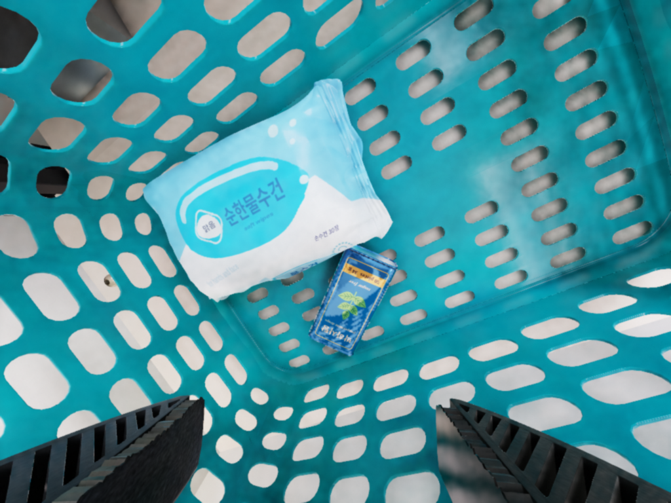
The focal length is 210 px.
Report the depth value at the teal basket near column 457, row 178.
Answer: The teal basket near column 457, row 178 is at a depth of 0.142 m.
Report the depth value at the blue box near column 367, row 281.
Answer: The blue box near column 367, row 281 is at a depth of 0.144 m.
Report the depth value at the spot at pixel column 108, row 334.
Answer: The spot at pixel column 108, row 334 is at a depth of 0.118 m.
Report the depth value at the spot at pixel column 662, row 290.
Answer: The spot at pixel column 662, row 290 is at a depth of 0.111 m.
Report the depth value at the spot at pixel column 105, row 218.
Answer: The spot at pixel column 105, row 218 is at a depth of 0.194 m.
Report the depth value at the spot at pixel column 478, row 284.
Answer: The spot at pixel column 478, row 284 is at a depth of 0.156 m.
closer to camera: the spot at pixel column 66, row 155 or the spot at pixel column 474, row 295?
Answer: In the comparison between the spot at pixel column 66, row 155 and the spot at pixel column 474, row 295, the closer to the camera is the spot at pixel column 66, row 155.
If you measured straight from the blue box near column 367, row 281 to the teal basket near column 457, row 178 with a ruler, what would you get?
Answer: The actual distance between the blue box near column 367, row 281 and the teal basket near column 457, row 178 is close to 0.092 m.
